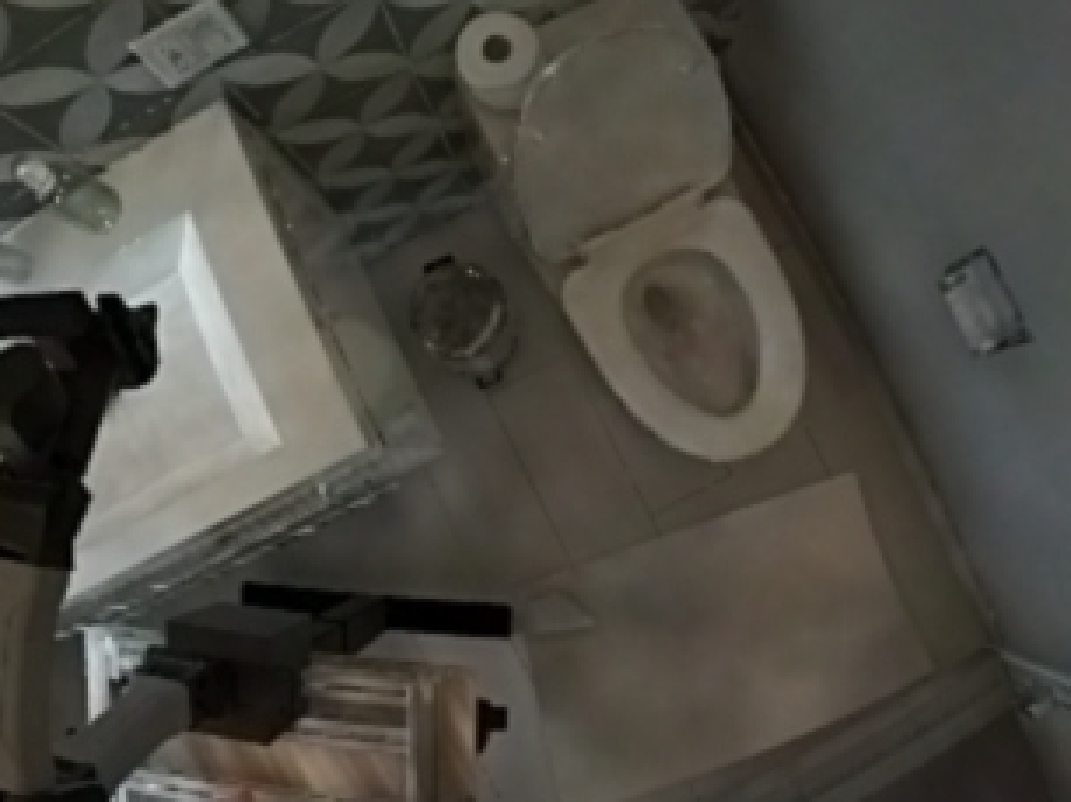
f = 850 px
(1) What is the width of the white toilet seat at 635,383 in cm?
Solution: Edge to edge, the white toilet seat at 635,383 spans 35cm.
(2) Determine whether the metal trash bin at 477,334 is narrower than 30cm.
Solution: Yes.
(3) Which would the camera see as farther away: the white toilet paper roll at 516,68 or the metal trash bin at 477,334?
Solution: When the white toilet paper roll at 516,68 and the metal trash bin at 477,334 are compared by camera distance, the farther is the metal trash bin.
(4) Of the bath mat at 722,649 and the white toilet seat at 635,383, which is a longer way from the camera?
Solution: Comparing the white toilet seat at 635,383 and the bath mat at 722,649, the more distant object is the bath mat.
